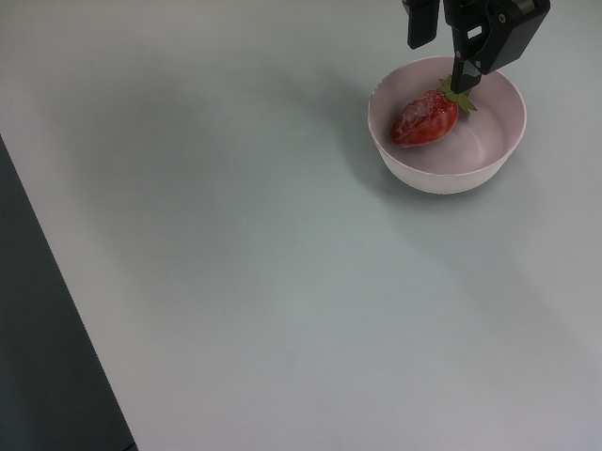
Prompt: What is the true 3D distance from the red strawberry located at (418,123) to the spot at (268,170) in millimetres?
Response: 127 millimetres or so.

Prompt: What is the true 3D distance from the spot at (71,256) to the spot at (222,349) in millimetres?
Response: 152 millimetres or so.

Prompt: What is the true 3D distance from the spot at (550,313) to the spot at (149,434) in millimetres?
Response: 288 millimetres or so.

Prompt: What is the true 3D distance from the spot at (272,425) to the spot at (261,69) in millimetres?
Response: 325 millimetres or so.

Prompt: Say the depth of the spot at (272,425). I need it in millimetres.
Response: I'd say 460 millimetres.

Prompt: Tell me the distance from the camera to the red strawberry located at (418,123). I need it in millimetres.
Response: Somewhere near 542 millimetres.

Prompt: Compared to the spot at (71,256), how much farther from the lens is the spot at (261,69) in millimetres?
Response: The spot at (261,69) sits 83 millimetres further back.

